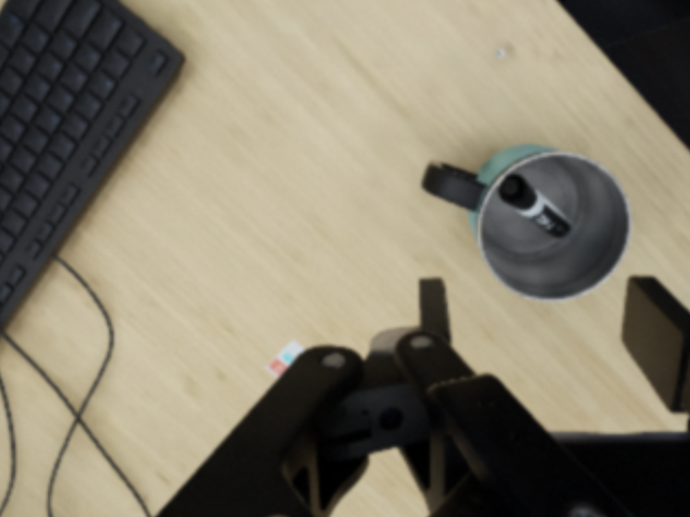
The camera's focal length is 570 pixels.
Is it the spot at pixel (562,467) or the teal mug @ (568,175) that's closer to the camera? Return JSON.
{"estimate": "spot at pixel (562,467)"}
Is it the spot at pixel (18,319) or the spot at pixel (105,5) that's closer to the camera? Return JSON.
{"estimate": "spot at pixel (105,5)"}
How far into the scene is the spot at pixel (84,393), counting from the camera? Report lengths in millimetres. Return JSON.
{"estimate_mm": 534}
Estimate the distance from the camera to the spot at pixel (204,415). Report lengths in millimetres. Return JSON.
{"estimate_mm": 521}
